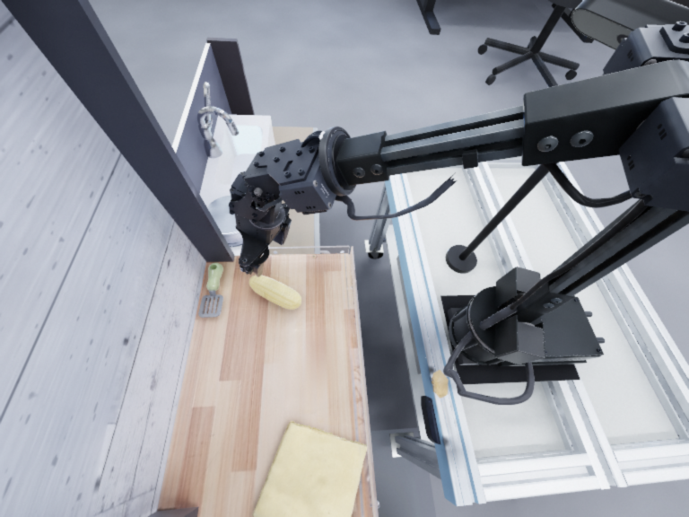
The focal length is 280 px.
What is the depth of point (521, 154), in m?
0.163
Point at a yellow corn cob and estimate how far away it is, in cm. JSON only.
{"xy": [293, 298], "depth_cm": 43.2}
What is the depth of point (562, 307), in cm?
42.1
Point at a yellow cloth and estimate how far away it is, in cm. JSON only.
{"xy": [315, 462], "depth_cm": 35.9}
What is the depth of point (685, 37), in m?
0.131
